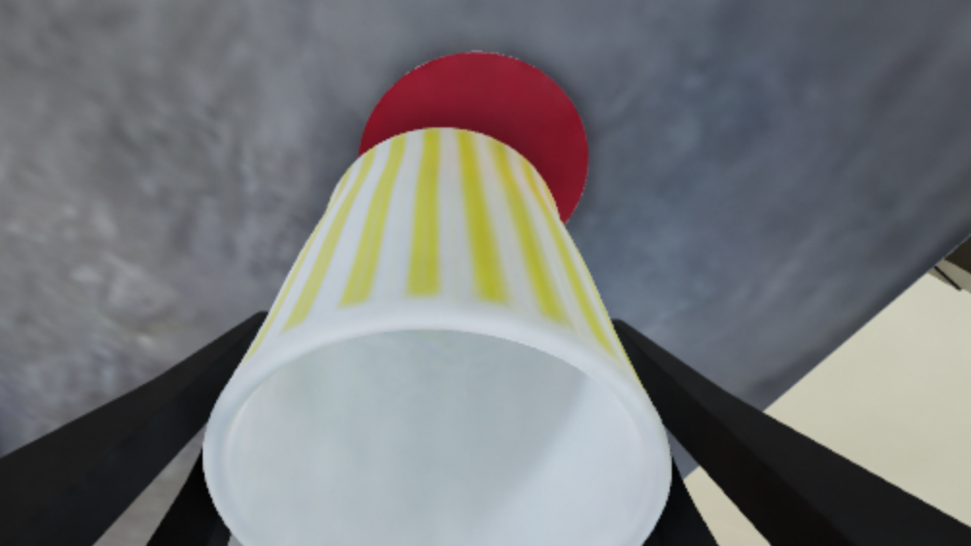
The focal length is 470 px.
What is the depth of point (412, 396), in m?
0.14
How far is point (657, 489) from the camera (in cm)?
7.7
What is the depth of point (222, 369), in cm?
8.5
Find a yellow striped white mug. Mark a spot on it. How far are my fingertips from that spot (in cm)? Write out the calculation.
Where the fingertips would meet: pixel (438, 336), depth ≈ 11.2 cm
Yellow striped white mug: pixel (371, 382), depth ≈ 14.0 cm
Forward = object depth − fingertip depth = 14.0 − 11.2 = 2.8 cm
Right of the fingertips ≈ -2.0 cm
Down from the fingertips ≈ 2.2 cm
Total distance = √(forward² + right² + down²) = √(2.8² + (-2.0)² + 2.2²) = 4.1 cm
